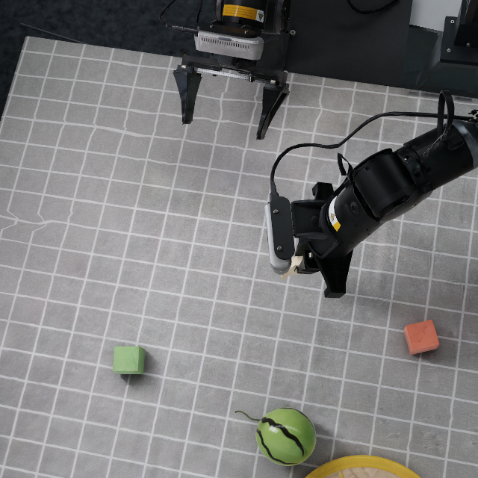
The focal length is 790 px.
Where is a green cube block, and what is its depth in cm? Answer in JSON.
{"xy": [127, 360], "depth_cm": 105.7}
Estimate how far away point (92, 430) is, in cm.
106.8
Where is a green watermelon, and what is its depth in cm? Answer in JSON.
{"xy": [278, 445], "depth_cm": 96.6}
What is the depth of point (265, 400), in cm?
105.6
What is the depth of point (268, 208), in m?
0.908
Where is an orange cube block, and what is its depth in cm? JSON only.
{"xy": [420, 337], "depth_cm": 102.5}
